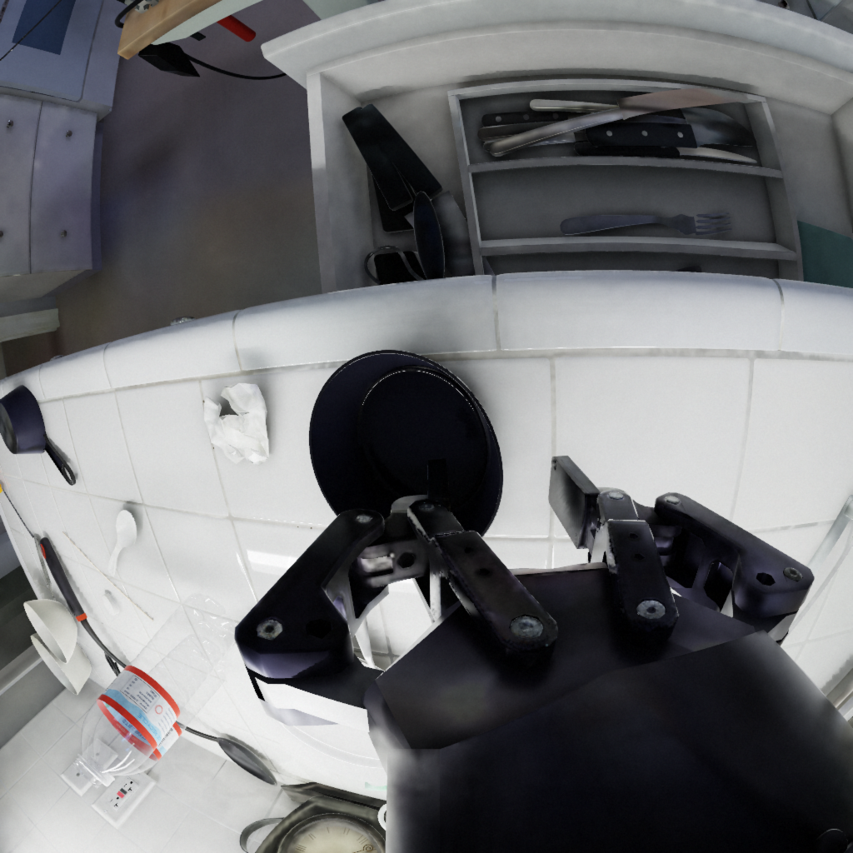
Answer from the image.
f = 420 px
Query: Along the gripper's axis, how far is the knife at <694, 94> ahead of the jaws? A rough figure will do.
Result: 6 inches.
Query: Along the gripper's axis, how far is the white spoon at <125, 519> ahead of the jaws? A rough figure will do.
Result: 5 inches.
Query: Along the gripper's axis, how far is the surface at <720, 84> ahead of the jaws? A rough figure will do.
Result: 7 inches.
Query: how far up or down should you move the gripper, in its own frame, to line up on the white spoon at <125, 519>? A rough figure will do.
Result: 4 inches down.
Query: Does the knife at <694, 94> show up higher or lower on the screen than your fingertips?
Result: Higher.
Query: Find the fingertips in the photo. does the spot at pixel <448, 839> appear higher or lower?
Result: Lower.
